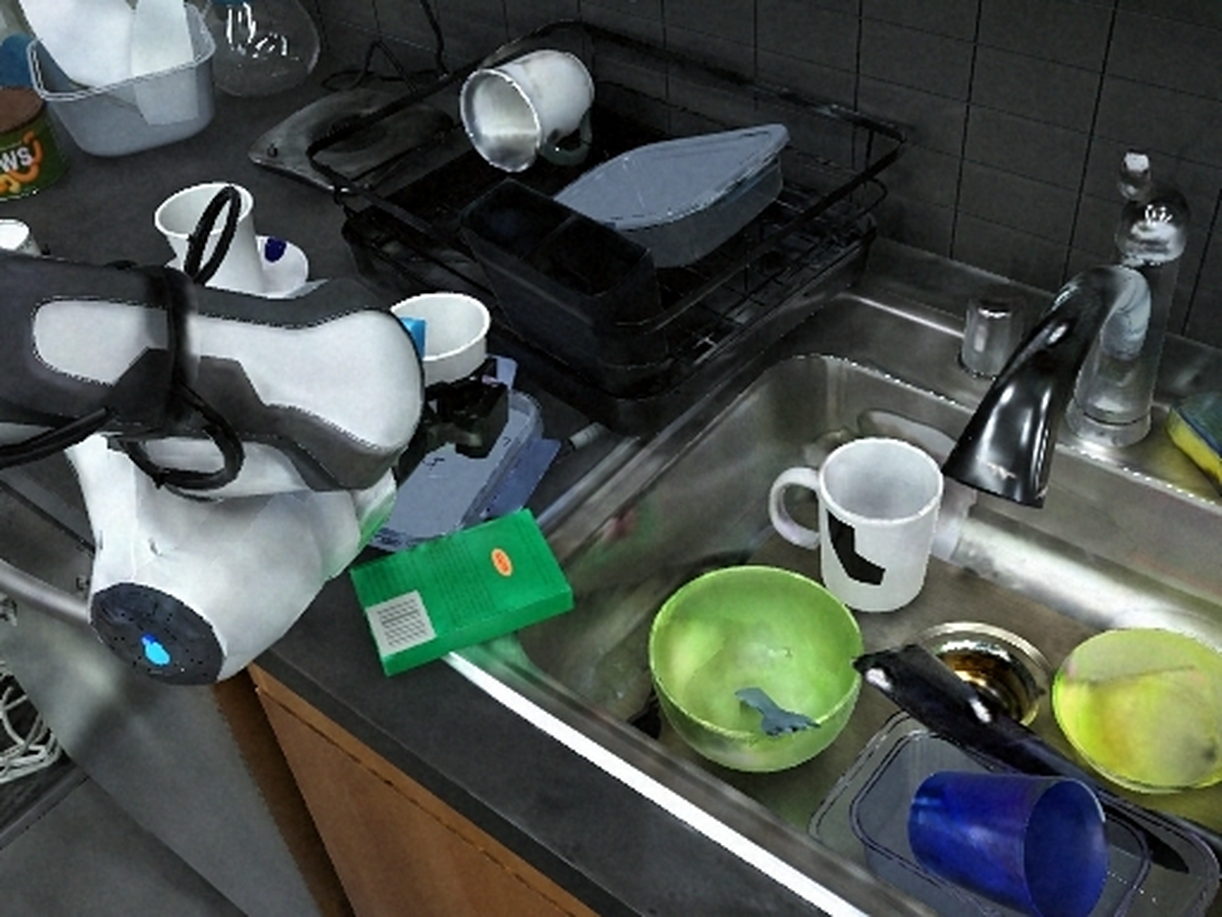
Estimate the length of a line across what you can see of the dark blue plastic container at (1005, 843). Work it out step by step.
Physical size ≈ 11.1 cm
Edge pixels: (909, 839), (1109, 849)
Size in the image = √((1109 - 909)² + (849 - 839)²) = 200 px
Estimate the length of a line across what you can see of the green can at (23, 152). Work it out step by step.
Physical size ≈ 6.4 cm
Edge pixels: (14, 131), (40, 191)
Size in the image = √((40 - 14)² + (191 - 131)²) = 65 px
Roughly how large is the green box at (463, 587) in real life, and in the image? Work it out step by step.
Physical size ≈ 12.6 cm
Edge pixels: (367, 623), (553, 555)
Size in the image = √((553 - 367)² + (623 - 555)²) = 198 px
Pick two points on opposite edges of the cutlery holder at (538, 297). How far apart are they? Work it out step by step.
Physical size ≈ 17.7 cm
Edge pixels: (463, 209), (668, 346)
Size in the image = √((668 - 463)² + (346 - 209)²) = 247 px
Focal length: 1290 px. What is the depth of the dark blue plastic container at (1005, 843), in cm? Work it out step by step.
Distance = focal length · physical size / size in the image = 1290 · 11.1 / 200 = 71.6 cm
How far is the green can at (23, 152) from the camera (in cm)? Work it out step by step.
Distance = focal length · physical size / size in the image = 1290 · 6.4 / 65 = 127.0 cm
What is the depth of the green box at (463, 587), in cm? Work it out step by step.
Distance = focal length · physical size / size in the image = 1290 · 12.6 / 198 = 82.1 cm
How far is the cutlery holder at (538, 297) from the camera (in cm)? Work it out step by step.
Distance = focal length · physical size / size in the image = 1290 · 17.7 / 247 = 92.4 cm
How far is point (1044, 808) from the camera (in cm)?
76.6
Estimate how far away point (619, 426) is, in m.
0.93
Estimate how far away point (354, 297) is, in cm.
59.3
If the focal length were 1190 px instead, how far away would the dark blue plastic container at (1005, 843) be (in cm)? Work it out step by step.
Distance = focal length · physical size / size in the image = 1190 · 11.1 / 200 = 66.0 cm
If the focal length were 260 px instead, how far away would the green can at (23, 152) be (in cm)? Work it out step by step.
Distance = focal length · physical size / size in the image = 260 · 6.4 / 65 = 25.6 cm
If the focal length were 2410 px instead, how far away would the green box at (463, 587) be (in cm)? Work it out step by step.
Distance = focal length · physical size / size in the image = 2410 · 12.6 / 198 = 153.4 cm
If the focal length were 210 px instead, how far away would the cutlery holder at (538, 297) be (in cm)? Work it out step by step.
Distance = focal length · physical size / size in the image = 210 · 17.7 / 247 = 15.0 cm
